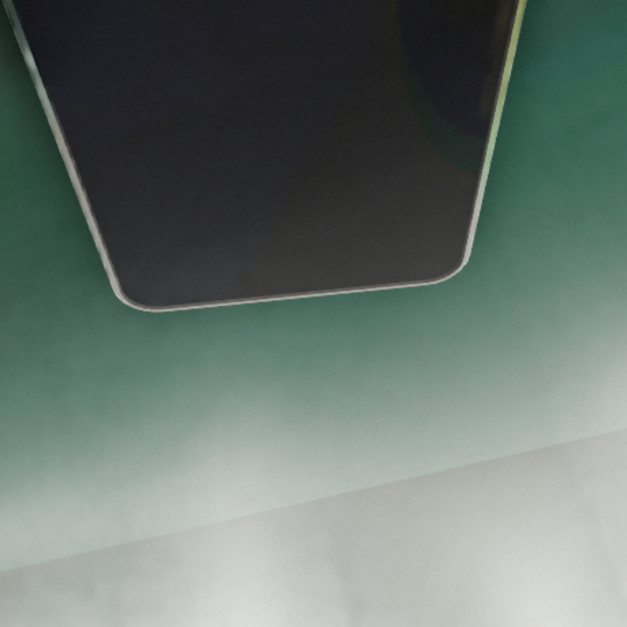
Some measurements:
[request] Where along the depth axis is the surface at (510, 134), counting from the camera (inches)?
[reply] about 5.2 in
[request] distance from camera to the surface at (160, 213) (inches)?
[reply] about 5.0 in
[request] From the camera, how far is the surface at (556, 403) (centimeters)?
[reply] about 24.0 cm
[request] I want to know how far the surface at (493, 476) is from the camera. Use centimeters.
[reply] about 28.8 cm
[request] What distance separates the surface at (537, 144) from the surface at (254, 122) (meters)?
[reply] about 0.062 m
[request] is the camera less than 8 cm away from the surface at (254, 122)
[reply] no
